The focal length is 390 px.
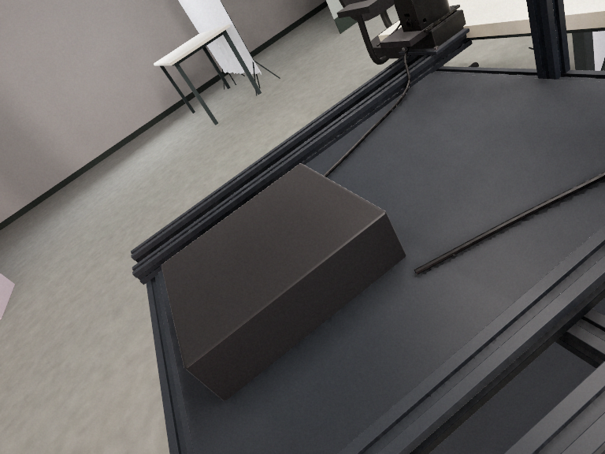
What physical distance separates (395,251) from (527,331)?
164mm

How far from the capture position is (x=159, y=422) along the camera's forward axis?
1405mm

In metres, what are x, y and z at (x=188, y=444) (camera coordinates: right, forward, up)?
(-0.119, 0.407, -0.227)

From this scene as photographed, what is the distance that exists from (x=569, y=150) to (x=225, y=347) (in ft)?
1.454

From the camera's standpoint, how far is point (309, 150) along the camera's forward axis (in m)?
0.755

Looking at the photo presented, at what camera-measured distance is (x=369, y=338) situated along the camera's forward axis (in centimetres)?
39.1

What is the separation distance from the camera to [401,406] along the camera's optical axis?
30.1cm

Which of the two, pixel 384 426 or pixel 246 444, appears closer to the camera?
pixel 384 426

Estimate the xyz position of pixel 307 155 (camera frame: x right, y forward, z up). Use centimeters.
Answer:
(1.0, 76.3, 13.9)

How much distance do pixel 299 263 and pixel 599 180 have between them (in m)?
0.317

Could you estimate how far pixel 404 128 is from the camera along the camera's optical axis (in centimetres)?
67.4

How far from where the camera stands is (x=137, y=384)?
1619mm

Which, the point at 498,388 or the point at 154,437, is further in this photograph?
the point at 154,437

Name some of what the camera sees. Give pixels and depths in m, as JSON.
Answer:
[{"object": "thin dark rod", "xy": [428, 266], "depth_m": 0.416}]

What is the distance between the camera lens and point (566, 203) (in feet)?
1.305

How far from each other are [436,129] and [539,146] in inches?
6.76

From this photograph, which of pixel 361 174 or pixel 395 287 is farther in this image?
pixel 361 174

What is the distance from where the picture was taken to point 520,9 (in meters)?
0.723
